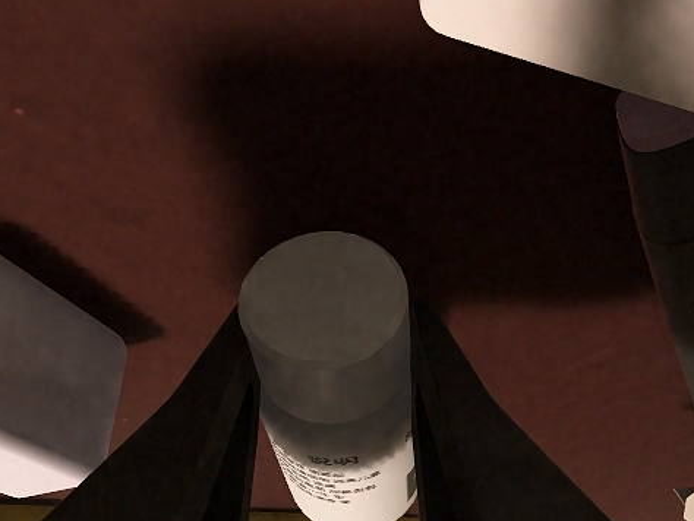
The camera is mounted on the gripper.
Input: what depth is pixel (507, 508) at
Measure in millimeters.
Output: Looks like 77 mm.
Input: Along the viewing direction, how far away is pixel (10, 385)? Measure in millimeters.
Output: Somewhere near 128 mm.
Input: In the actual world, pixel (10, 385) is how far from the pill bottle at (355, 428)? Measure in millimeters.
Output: It comes to 64 mm.
